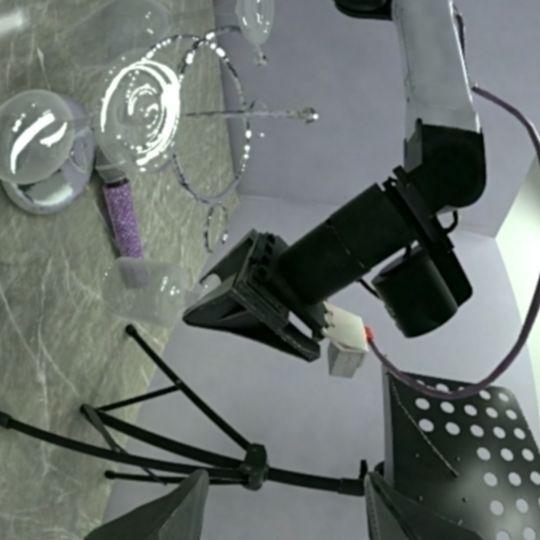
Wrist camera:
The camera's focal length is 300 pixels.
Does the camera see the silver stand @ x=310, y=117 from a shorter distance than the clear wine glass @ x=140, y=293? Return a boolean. True
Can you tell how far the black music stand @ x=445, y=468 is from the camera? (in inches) 10 inches
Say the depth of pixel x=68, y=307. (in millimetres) 357 millimetres
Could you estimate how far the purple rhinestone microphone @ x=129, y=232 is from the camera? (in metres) 0.42 metres
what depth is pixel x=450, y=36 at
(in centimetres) 18 centimetres
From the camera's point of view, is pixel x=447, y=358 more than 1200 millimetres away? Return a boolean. False
